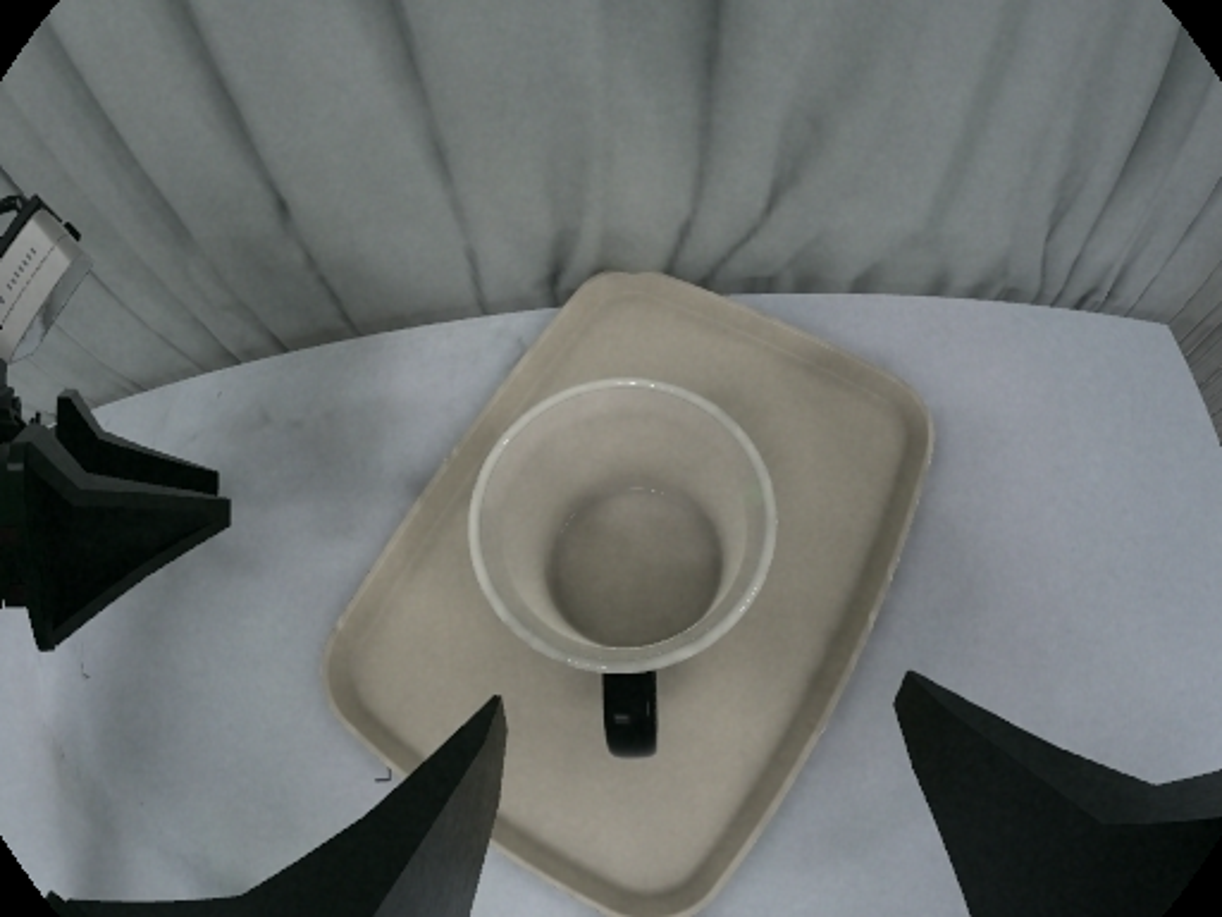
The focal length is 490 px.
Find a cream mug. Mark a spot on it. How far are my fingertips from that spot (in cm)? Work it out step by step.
Where the fingertips would meet: at (716, 718), depth: about 8.7 cm
Cream mug: at (605, 533), depth: about 19.0 cm
Ahead = object depth - fingertip depth = 19.0 - 8.7 = 10.3 cm
Right of the fingertips: about -2.3 cm
Down from the fingertips: about -2.2 cm
Total distance = sqrt(ahead^2 + right^2 + down^2) = sqrt(10.3^2 + (-2.3)^2 + (-2.2)^2) = 10.8 cm
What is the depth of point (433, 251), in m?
0.216
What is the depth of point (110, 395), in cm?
28.9
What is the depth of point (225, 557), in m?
0.210
